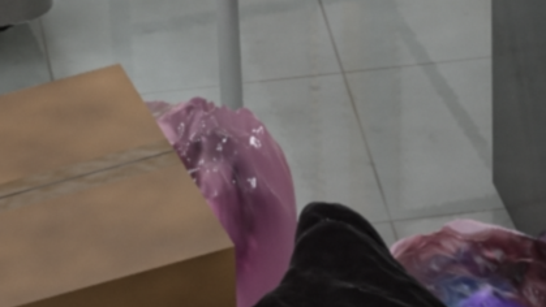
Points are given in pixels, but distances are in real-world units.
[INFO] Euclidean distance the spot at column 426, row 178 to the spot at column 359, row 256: 1.6 ft
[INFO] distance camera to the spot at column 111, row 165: 14.2 ft
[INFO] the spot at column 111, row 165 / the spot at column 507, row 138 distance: 1.9 ft
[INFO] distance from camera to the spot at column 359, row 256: 14.5 ft
